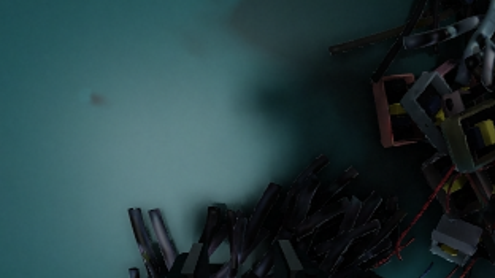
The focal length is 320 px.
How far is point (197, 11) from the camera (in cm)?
18.7
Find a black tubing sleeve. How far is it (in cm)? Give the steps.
Position in the image: (299, 213)
Endpoints: (291, 230), (314, 174)
Size in the image = √((314 - 291)² + (230 - 174)²) = 61 px
Physical size ≈ 3.7 cm
Distance from the camera = focal length × physical size / size in the image = 320 × 3.7 / 61 = 19.4 cm
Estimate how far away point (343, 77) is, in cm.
19.0
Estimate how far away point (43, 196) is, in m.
0.206
